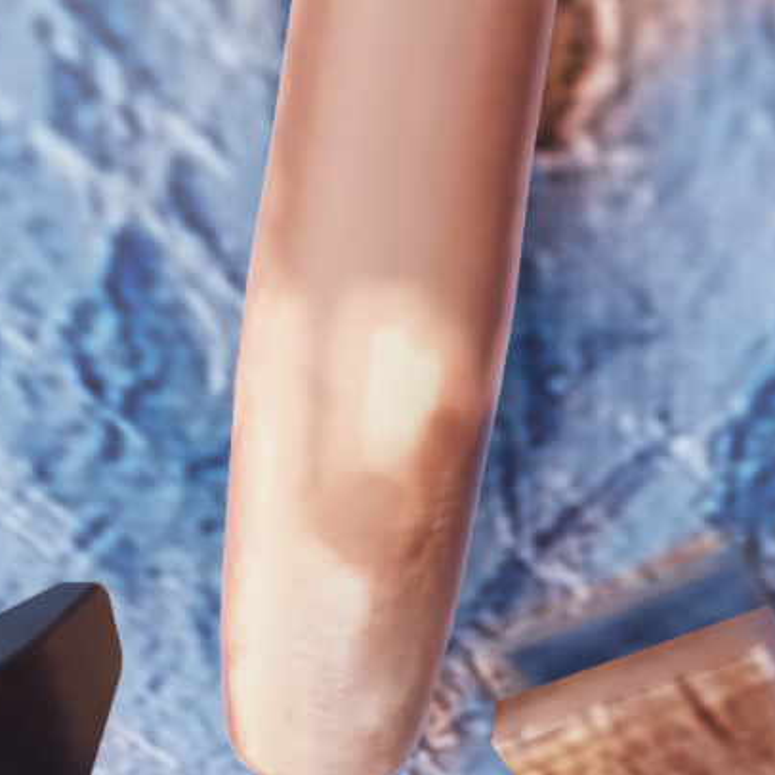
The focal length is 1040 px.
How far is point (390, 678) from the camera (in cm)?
14.2
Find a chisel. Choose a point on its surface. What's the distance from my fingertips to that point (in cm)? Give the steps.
Where the fingertips would meet: at (549, 629), depth ≈ 10.4 cm
Chisel: at (329, 411), depth ≈ 12.0 cm
Forward = object depth − fingertip depth = 12.0 − 10.4 = 1.6 cm
Right of the fingertips ≈ -2.5 cm
Down from the fingertips ≈ -2.4 cm
Total distance = √(forward² + right² + down²) = √(1.6² + (-2.5)² + (-2.4)²) = 3.8 cm
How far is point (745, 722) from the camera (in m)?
0.159
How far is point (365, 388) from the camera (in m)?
0.119
